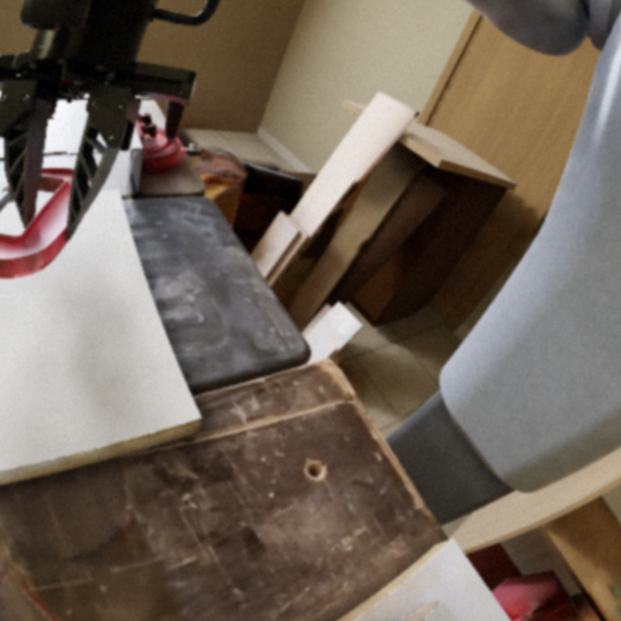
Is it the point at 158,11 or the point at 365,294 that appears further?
the point at 365,294

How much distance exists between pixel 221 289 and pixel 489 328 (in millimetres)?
209

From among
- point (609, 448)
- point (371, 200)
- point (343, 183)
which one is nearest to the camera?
point (609, 448)

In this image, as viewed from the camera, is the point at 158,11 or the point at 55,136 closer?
the point at 158,11

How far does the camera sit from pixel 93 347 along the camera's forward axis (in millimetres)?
179

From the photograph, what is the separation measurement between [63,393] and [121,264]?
0.110 m

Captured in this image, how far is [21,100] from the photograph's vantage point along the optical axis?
0.123m

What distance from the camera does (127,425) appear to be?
0.158 m

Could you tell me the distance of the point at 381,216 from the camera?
1325 millimetres

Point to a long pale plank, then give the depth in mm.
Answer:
(332, 189), 1191 mm

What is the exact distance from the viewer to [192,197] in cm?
36.2

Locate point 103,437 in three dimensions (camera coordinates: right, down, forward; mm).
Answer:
(-101, 62, 148)

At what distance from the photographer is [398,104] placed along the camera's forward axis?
3.387 ft

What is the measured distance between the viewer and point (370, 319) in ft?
5.727

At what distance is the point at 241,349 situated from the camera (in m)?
0.245

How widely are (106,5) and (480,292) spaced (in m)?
1.934

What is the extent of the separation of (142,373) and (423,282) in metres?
1.591

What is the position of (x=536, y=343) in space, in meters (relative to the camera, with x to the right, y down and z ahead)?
(0.150, 0.022, 0.205)
